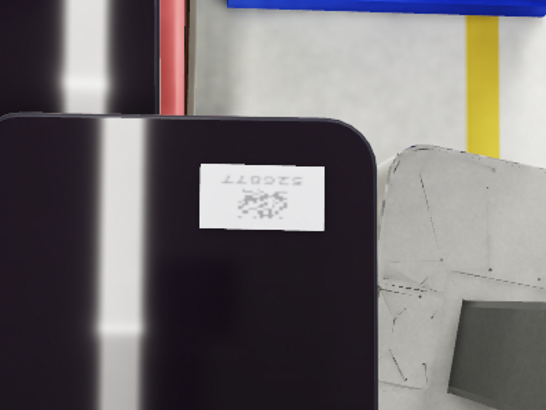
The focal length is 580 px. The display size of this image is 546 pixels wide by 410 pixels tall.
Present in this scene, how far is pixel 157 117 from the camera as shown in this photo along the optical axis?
109 mm

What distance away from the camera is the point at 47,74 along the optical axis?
12.8cm

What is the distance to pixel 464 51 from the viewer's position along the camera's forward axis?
3.624ft

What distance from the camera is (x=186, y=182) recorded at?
0.107 m

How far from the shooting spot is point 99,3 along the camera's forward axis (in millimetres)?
133

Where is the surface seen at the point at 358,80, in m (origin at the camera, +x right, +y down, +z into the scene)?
(0.141, -0.209, 1.061)

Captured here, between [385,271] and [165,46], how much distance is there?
0.638 meters

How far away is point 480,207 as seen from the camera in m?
0.796

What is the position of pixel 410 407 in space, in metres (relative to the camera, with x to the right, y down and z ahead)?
(0.173, 0.259, 0.740)

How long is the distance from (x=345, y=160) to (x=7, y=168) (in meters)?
0.062

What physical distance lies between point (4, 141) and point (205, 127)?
0.037 m

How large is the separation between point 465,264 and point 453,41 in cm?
48.5

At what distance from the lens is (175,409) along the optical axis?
0.329ft

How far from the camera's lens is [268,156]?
111 millimetres

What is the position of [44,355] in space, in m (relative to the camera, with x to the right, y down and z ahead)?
(-0.041, 0.027, 0.098)

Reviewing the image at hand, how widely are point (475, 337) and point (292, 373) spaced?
26.63 inches

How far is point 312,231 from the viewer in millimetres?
110
